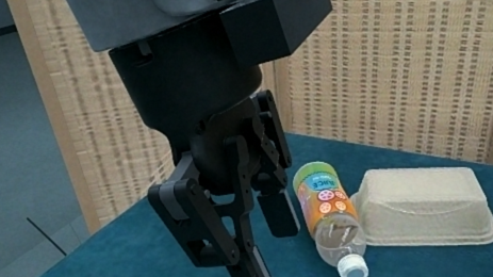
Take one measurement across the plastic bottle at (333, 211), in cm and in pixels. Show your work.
Actual span ≈ 5.9 cm
Opposite edges: (306, 224), (351, 204)
Apparent span = √((351 - 306)² + (224 - 204)²) = 49 px
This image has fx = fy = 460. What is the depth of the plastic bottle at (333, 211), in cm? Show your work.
Distance from the camera = focal length × actual span / apparent span = 460 × 5.9 / 49 = 55.4 cm
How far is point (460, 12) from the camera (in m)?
0.862
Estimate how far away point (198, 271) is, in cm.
55.3
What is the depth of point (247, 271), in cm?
27.9
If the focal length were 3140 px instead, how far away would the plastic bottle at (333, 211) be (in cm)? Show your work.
Distance from the camera = focal length × actual span / apparent span = 3140 × 5.9 / 49 = 378.1 cm
